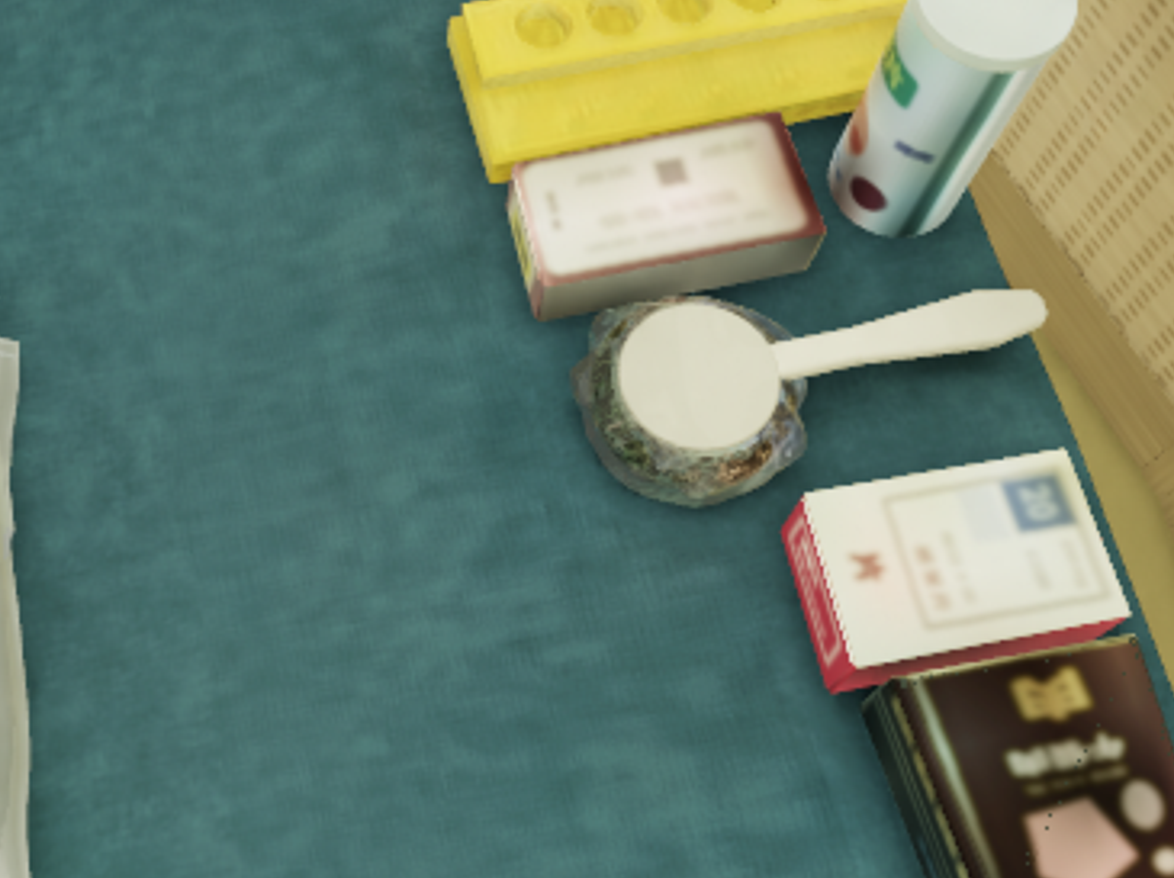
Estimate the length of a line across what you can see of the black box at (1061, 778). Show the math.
True size ≈ 9.4 cm
Edges: (907, 830), (1170, 742)
Apparent size = √((1170 - 907)² + (830 - 742)²) = 277 px
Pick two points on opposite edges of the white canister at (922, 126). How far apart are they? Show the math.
True size ≈ 5.3 cm
Edges: (862, 96), (983, 157)
Apparent size = √((983 - 862)² + (157 - 96)²) = 136 px
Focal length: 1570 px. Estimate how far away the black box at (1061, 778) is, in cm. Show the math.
Distance = focal length · true size / apparent size = 1570 · 9.4 / 277 = 53.3 cm
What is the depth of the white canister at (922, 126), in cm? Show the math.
Distance = focal length · true size / apparent size = 1570 · 5.3 / 136 = 61.2 cm
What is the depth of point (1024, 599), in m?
0.572
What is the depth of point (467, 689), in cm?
59.6
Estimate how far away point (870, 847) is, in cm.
57.7
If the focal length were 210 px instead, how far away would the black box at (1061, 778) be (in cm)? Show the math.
Distance = focal length · true size / apparent size = 210 · 9.4 / 277 = 7.1 cm
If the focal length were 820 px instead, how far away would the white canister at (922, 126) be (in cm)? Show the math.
Distance = focal length · true size / apparent size = 820 · 5.3 / 136 = 32.0 cm
